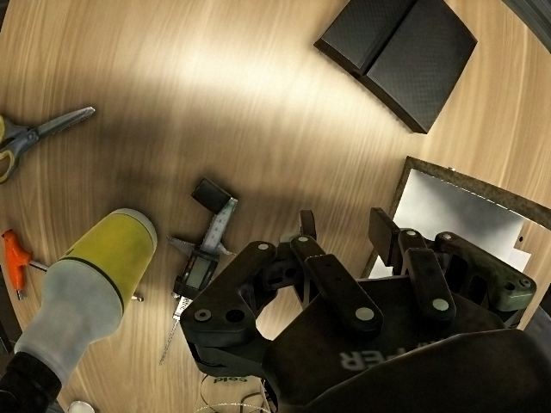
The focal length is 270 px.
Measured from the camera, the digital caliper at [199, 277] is 0.280 meters away.
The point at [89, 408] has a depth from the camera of 0.364 meters.
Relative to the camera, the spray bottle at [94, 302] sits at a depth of 0.141 meters.
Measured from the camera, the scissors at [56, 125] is 0.213 meters away.
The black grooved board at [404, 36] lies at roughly 0.214 meters from the camera.
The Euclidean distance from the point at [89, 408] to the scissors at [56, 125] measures 0.557 meters.
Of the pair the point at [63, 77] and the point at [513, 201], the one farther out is the point at [63, 77].
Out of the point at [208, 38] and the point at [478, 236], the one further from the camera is the point at [478, 236].
